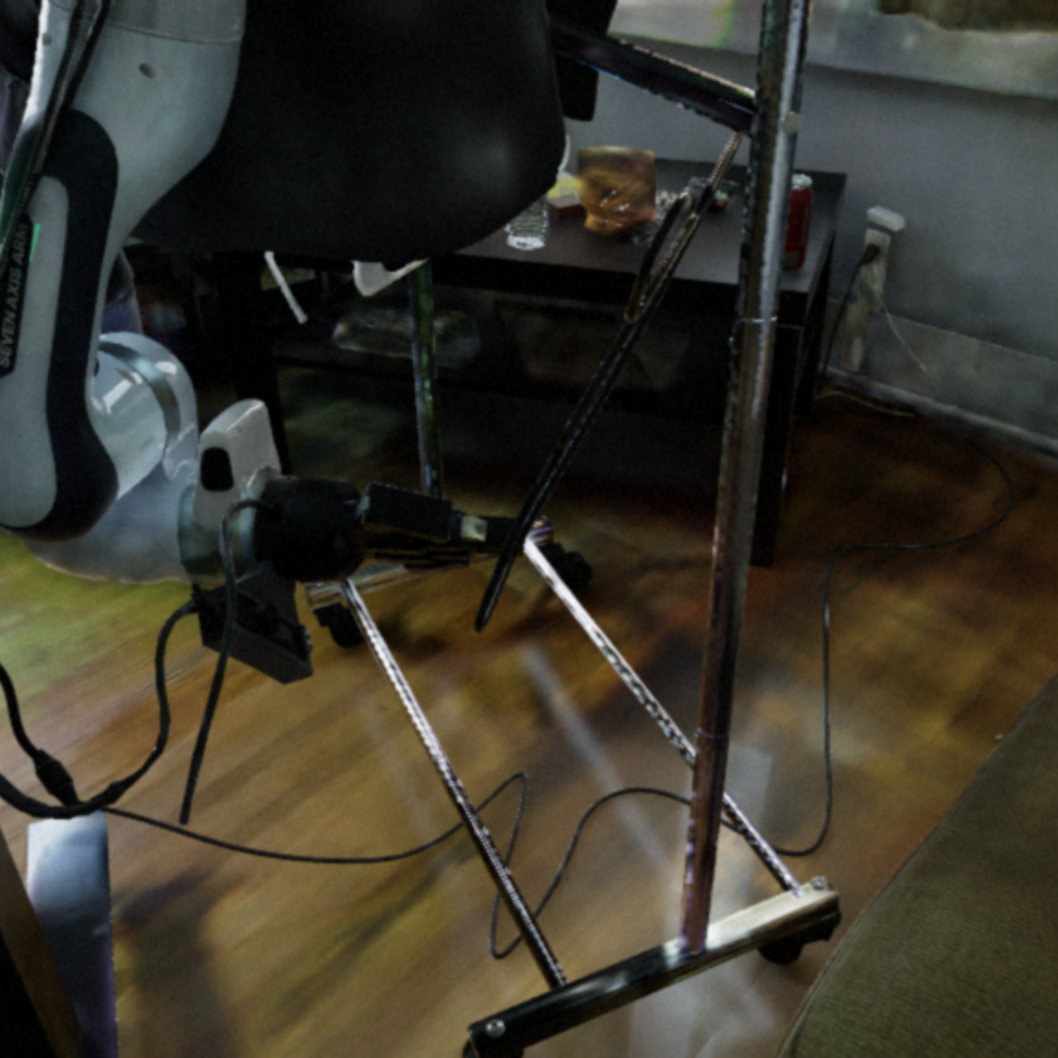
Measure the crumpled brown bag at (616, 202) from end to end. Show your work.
Real span ≈ 12.3 cm
Endpoints: (616, 146), (616, 233)
Span in the image = 233 − 146 = 87 px
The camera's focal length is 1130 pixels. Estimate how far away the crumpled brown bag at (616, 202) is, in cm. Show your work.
Depth = focal length × real span ÷ span in the image = 1130 × 12.3 ÷ 87 = 159.8 cm
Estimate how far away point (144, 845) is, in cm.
130.1
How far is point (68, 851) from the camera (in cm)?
115.9
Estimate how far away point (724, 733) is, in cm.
89.5
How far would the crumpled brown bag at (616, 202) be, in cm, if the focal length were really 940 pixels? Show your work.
Depth = focal length × real span ÷ span in the image = 940 × 12.3 ÷ 87 = 132.9 cm
